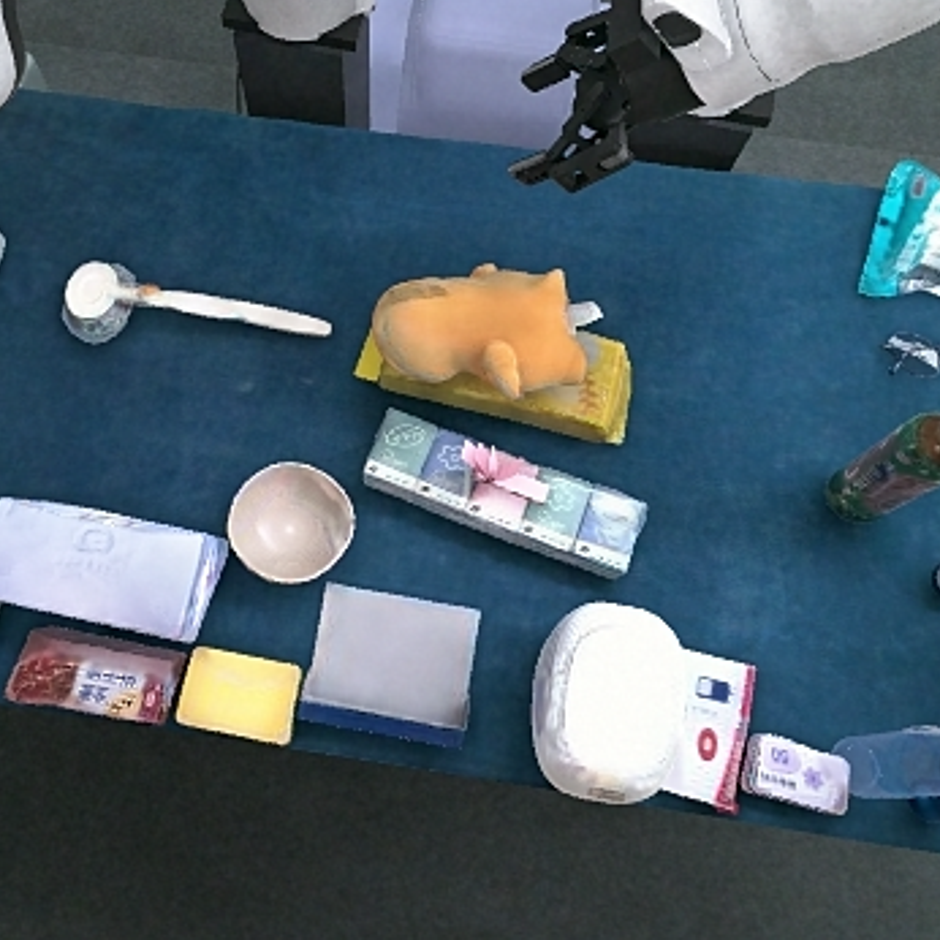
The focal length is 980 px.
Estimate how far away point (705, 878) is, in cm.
158.1
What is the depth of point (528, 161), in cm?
78.1
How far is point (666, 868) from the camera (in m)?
1.587
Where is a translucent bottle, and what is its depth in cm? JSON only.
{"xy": [922, 775], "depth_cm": 79.2}
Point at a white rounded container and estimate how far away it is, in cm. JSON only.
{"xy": [601, 672], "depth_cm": 83.9}
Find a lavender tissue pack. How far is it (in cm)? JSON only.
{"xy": [180, 569], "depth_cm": 91.2}
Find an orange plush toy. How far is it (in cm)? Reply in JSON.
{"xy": [514, 330], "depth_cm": 93.1}
